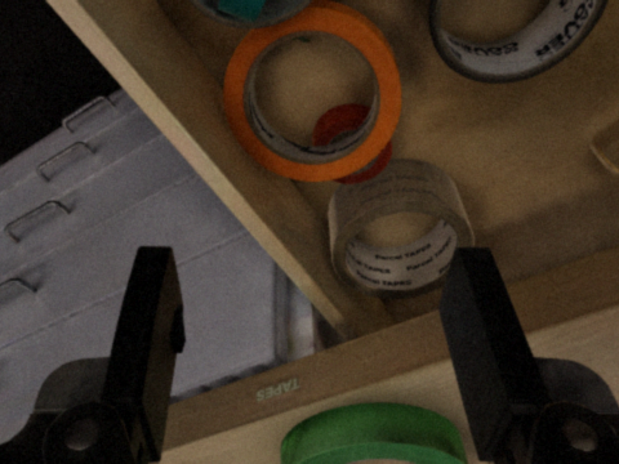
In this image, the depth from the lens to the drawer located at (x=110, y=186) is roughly 730 mm.
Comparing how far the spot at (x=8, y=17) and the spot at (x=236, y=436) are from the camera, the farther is the spot at (x=8, y=17).
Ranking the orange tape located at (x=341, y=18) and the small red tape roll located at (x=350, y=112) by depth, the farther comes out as the small red tape roll.
